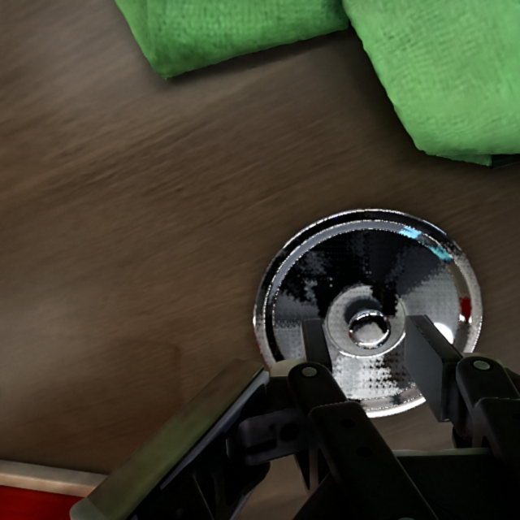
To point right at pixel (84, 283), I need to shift twelve centimetres to the left and one centimetre up.
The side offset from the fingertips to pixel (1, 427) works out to seventeen centimetres to the left.
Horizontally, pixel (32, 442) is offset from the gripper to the left.
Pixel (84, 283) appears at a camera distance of twenty centimetres.
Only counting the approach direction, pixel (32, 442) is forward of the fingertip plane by three centimetres.
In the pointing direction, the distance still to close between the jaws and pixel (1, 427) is three centimetres.
